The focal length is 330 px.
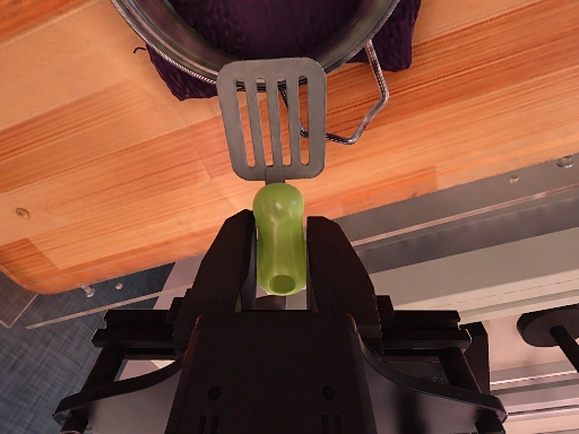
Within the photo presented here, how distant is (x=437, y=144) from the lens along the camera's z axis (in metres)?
0.16

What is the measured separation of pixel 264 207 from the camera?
10.8 centimetres

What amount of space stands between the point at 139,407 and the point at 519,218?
0.47 meters

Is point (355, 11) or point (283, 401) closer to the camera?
point (283, 401)

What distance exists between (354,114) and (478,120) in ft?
0.20

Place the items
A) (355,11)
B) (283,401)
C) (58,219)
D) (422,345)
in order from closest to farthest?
(283,401) < (422,345) < (355,11) < (58,219)

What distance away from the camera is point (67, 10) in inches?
5.28

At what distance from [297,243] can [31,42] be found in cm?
14.5

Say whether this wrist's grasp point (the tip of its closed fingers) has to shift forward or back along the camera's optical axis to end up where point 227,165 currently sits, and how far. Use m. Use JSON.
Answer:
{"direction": "forward", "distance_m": 0.047}

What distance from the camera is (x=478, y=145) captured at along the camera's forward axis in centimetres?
16.4

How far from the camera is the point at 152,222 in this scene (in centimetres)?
19.7

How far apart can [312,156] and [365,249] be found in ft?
1.16

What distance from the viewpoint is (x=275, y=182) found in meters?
0.12

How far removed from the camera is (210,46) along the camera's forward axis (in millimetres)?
128

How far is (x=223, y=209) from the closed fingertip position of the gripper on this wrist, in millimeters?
74

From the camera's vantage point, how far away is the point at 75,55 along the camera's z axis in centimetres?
14.4

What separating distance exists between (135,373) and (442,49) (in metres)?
1.50

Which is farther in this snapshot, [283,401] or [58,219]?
[58,219]

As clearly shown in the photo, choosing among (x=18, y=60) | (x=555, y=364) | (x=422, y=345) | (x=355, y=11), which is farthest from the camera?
(x=555, y=364)

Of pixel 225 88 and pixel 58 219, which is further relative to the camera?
pixel 58 219

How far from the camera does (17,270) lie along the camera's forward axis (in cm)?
22.4

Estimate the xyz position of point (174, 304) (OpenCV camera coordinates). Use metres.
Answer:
(-0.032, 0.025, 0.091)

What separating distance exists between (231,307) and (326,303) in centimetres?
2.5

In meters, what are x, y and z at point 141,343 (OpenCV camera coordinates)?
(-0.039, 0.033, 0.086)

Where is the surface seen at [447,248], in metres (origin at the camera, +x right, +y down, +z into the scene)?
(0.212, 0.042, 0.437)

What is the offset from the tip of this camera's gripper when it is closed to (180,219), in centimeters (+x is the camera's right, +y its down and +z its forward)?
(-6.3, -0.7, 6.9)

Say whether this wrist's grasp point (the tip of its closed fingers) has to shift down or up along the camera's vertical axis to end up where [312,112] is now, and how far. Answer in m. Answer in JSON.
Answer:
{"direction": "up", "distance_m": 0.041}
